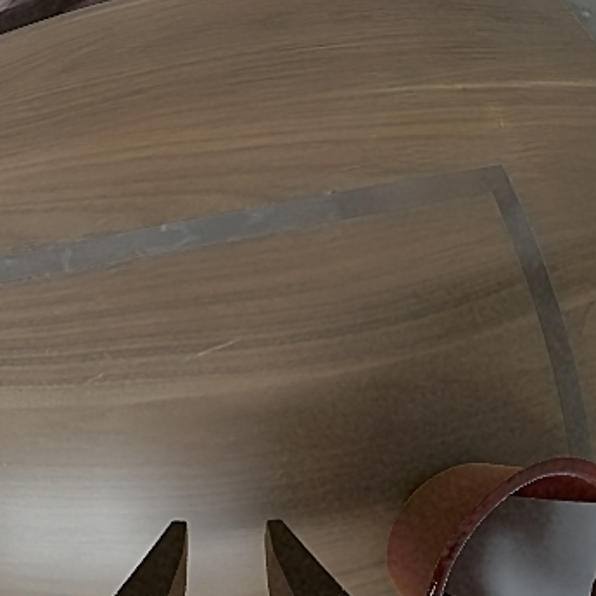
**Question:** Looking at this photo, what's the depth of the surface at [489, 501]?
(A) 71 millimeters
(B) 126 millimeters
**Answer:** B

**Question:** The surface at [83, 102] and the surface at [396, 412]: which is further from the camera?
(A) the surface at [83, 102]
(B) the surface at [396, 412]
**Answer:** A

**Question:** Is the surface at [562, 332] set back farther from the camera than the surface at [564, 152]?
(A) Yes
(B) No
**Answer:** B

**Question:** If I'm looking through this camera, how far away is the surface at [87, 199]?
(A) 359 millimeters
(B) 236 millimeters
**Answer:** B

